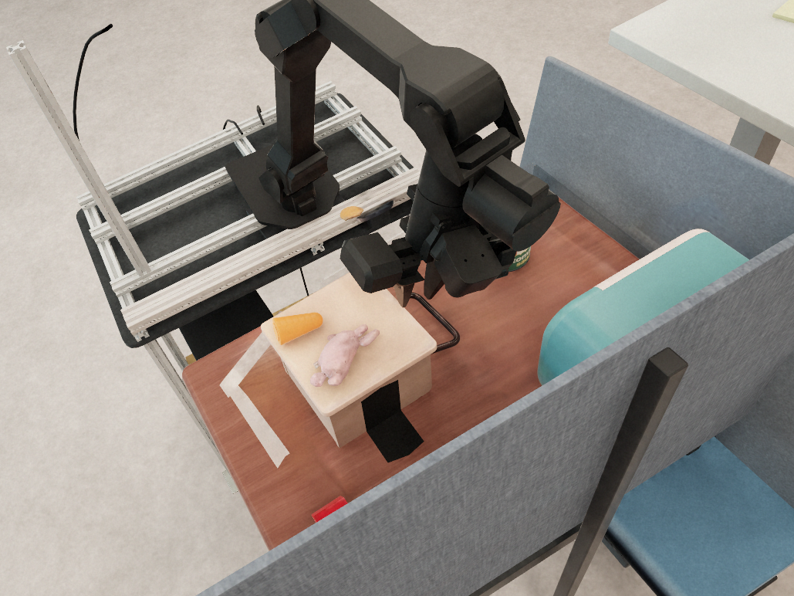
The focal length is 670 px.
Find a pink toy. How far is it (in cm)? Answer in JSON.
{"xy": [336, 360], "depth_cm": 71.8}
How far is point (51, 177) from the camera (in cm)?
238.6
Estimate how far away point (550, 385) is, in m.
0.484
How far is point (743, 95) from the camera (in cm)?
97.2
